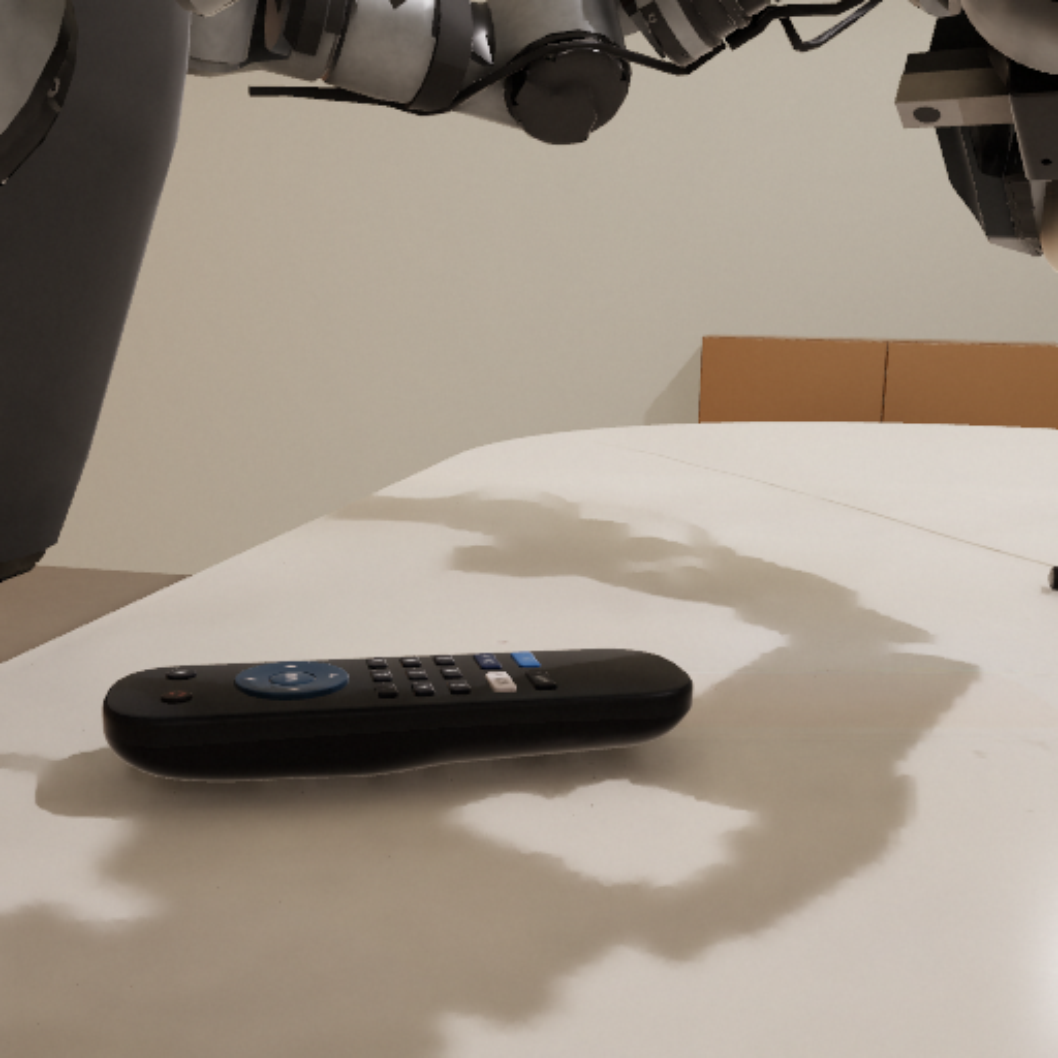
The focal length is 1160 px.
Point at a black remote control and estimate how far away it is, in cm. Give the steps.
Position in the image: (286, 726)
Edge pixels: (103, 727), (692, 703)
Size in pixels = √((692 − 103)² + (727 − 703)²) = 589 px
Actual size ≈ 13.4 cm
Distance = focal length × actual size / size in pixels = 1160 × 13.4 / 589 = 26.4 cm
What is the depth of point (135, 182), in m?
0.420
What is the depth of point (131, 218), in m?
0.428
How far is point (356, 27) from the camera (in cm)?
52.4
